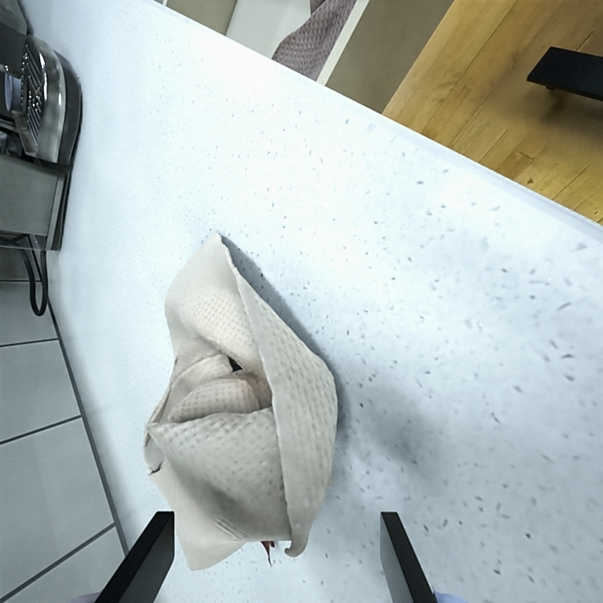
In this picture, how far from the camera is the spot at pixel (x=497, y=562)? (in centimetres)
10.9cm
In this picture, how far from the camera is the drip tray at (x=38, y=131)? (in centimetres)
37.7cm
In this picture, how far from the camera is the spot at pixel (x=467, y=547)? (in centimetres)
11.5cm
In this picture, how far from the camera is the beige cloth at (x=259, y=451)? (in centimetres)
11.1cm
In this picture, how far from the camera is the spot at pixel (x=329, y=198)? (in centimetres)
14.7cm
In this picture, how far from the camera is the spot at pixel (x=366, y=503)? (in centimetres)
14.4cm
